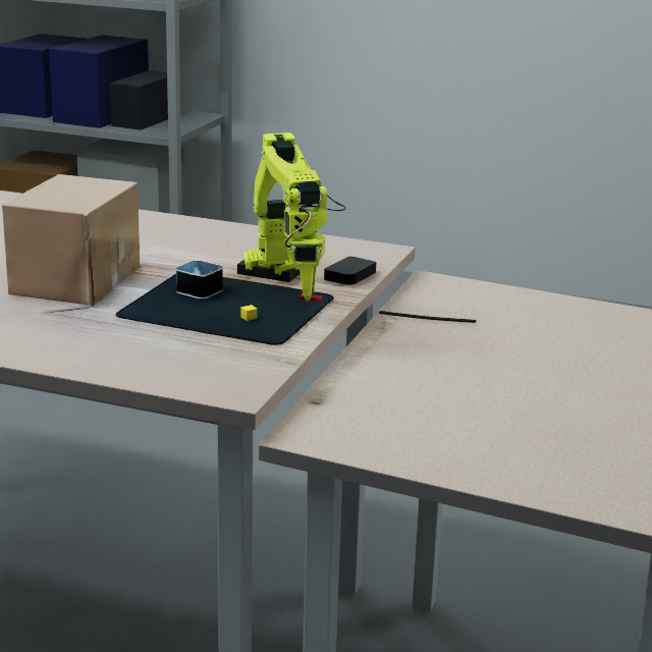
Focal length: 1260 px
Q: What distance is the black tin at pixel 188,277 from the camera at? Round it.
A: 2.1 meters.
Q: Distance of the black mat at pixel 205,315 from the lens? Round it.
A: 2.0 meters.
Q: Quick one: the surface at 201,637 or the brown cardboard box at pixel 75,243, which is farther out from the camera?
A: The surface at 201,637.
